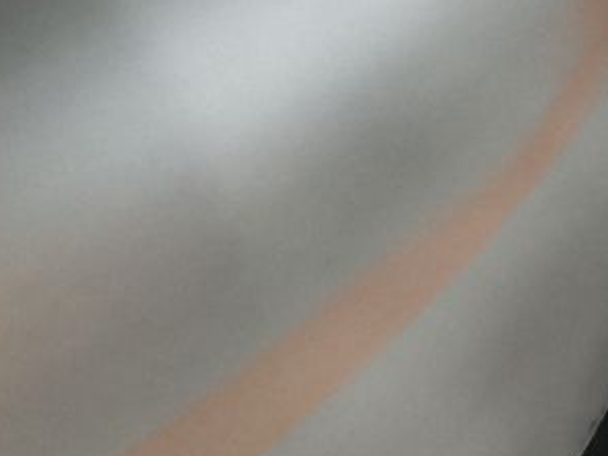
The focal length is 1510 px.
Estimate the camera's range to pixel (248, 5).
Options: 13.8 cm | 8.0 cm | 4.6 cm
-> 8.0 cm
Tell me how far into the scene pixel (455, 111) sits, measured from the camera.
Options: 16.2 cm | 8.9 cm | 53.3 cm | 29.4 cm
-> 8.9 cm
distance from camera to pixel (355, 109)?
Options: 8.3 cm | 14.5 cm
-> 8.3 cm
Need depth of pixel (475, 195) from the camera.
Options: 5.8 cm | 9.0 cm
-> 9.0 cm
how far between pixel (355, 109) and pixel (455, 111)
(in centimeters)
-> 0.8 cm
